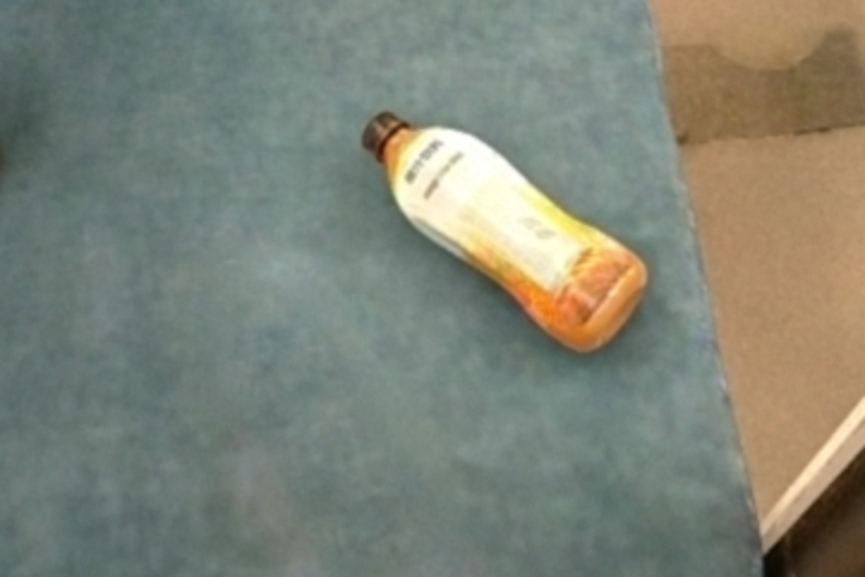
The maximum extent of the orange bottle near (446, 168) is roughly 187 millimetres.
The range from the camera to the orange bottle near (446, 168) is 704 millimetres.
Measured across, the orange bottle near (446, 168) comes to 60 millimetres.
